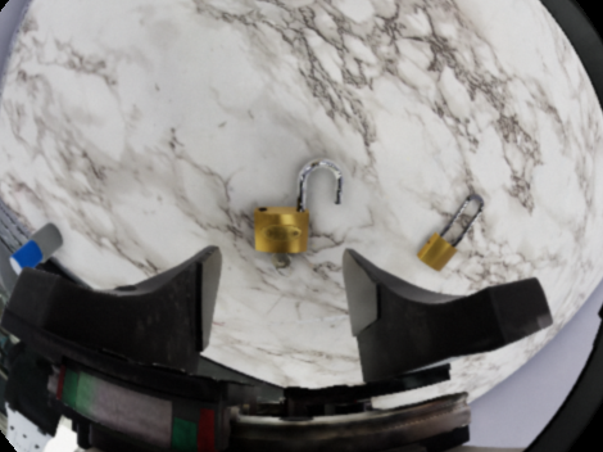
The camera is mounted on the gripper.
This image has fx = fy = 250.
(1) Give the depth of the grey blue cylinder at (50, 234) relative to the camera. Use cm.
Solution: 16.1 cm
(2) How far away from the viewer does the brass padlock at (289, 226) sit? Use cm.
Solution: 16.5 cm
(3) I need to know which of point (128, 143) and point (276, 360) is farther from the camera.
Solution: Point (276, 360)
(4) Which of point (307, 131) and point (426, 209) is at the greater distance from the camera?
Solution: Point (426, 209)
(5) Tell me the distance between the camera and point (538, 105). Use cm.
Solution: 13.3 cm
